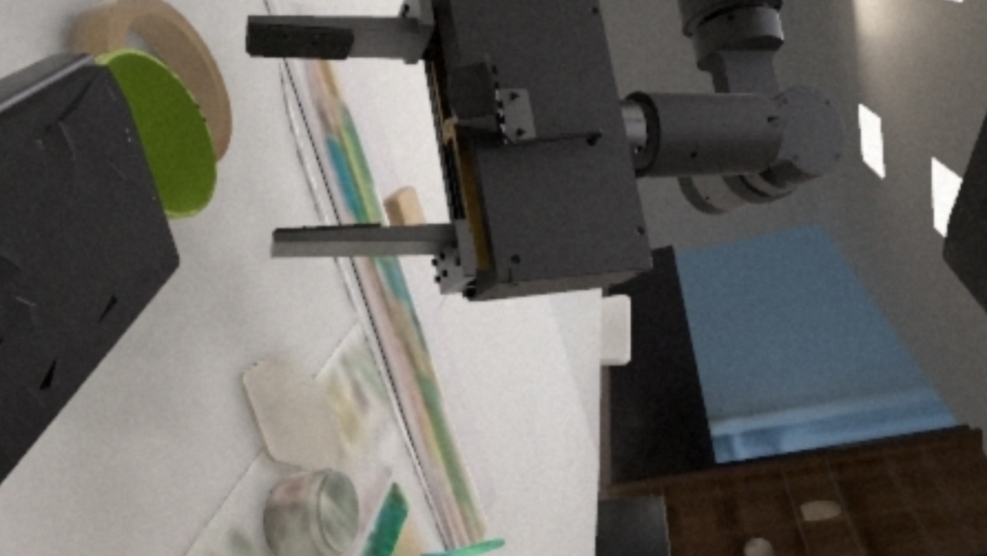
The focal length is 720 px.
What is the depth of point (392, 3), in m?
0.903
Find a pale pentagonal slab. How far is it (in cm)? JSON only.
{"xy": [310, 424], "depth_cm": 50.3}
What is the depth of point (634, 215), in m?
0.355
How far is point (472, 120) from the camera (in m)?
0.313
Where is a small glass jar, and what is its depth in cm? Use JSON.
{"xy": [306, 508], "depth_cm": 43.2}
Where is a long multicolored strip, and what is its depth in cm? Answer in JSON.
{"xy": [397, 324], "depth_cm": 68.5}
